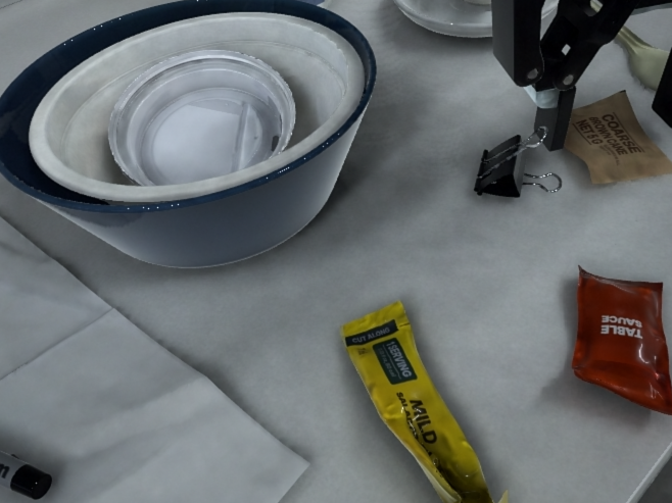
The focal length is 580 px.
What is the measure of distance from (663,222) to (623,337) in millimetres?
82

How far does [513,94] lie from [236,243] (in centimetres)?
20.5

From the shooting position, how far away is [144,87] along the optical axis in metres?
0.308

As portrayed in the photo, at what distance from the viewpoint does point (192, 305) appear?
0.866 ft

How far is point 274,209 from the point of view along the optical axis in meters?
0.238

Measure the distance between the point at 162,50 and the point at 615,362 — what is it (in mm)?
276

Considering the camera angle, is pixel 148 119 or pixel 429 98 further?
pixel 429 98

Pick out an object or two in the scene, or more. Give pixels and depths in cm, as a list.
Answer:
- small black clip [498, 159]: 29.6 cm
- plastic lid [166, 153]: 30.3 cm
- brown paper packet [622, 155]: 29.9 cm
- red sauce packet [602, 357]: 21.8 cm

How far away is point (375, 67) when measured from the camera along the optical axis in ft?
0.855

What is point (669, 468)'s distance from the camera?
1.013 m

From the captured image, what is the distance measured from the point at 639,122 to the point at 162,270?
0.270m

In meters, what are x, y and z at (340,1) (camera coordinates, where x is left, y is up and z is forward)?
(-0.004, 0.199, 0.465)

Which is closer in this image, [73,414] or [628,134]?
[73,414]

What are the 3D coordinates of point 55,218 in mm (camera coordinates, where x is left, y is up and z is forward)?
(151, 18, 314)

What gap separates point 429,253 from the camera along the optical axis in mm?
272

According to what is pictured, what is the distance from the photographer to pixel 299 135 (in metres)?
0.326

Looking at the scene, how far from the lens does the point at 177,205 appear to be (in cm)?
20.9

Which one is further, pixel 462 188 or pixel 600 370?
pixel 462 188
